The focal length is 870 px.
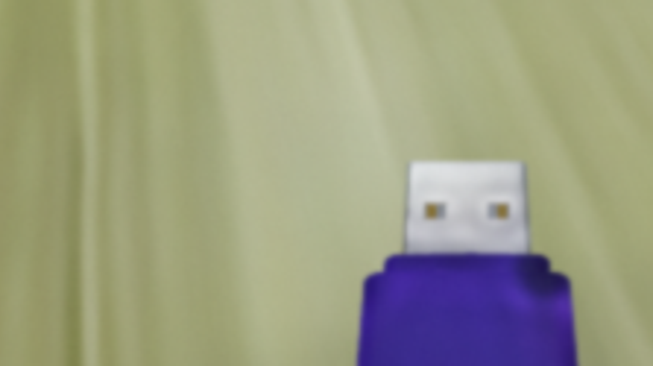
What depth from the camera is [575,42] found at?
0.151m

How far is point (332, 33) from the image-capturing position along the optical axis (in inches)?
6.29

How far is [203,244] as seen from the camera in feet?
0.443

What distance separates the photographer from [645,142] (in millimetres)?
136

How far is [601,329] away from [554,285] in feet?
0.160

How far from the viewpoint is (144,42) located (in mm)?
164

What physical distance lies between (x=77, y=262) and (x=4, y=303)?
0.036 ft

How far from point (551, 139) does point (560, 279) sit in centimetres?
6.8

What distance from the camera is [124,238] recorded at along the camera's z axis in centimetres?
13.8

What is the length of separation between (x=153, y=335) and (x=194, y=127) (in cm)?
3.8

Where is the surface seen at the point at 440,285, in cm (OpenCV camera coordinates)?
(1.0, 0.9, 7.5)

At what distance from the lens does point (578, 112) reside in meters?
0.141

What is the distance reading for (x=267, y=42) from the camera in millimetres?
160

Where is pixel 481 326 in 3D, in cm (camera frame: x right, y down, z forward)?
(1.3, 1.2, 7.2)

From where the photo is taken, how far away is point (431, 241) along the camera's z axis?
0.080 m

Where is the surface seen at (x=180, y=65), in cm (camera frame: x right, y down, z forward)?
(-2.5, -2.1, 15.9)
